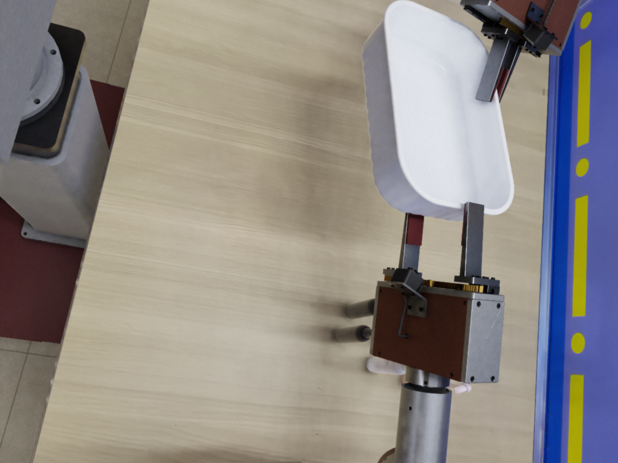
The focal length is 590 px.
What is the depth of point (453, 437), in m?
0.95
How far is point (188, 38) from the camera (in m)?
0.97
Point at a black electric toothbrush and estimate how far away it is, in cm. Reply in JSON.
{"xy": [368, 306], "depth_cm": 83.5}
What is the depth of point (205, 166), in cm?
92.8
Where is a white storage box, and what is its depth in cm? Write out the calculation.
Position in the image: (437, 143)
Opposite edges: (412, 1), (450, 220)
Apparent size = sqrt((450 - 412)^2 + (220 - 1)^2) = 222 px
Real size: about 25.1 cm
Distance = focal length * real size / apparent size = 590 * 25.1 / 222 = 66.7 cm
